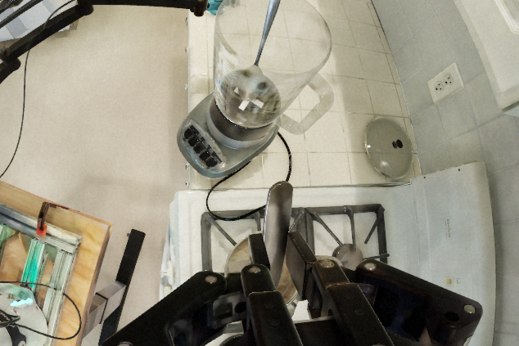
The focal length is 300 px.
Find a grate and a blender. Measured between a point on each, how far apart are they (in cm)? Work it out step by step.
Grate: pixel (379, 210), depth ≈ 67.7 cm
Blender: pixel (191, 137), depth ≈ 57.0 cm
Gap across the image ≈ 47.8 cm
Depth gap = 67.7 - 57.0 = 10.7 cm
Total distance = sqrt(gap across the image^2 + depth gap^2) = sqrt(47.8^2 + 10.7^2) = 49.0 cm
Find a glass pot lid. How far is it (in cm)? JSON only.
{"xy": [397, 157], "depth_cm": 68.1}
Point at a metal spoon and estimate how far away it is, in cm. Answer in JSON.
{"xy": [273, 10], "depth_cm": 35.3}
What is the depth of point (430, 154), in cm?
67.4
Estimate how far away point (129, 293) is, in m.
1.397
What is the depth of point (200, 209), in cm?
63.1
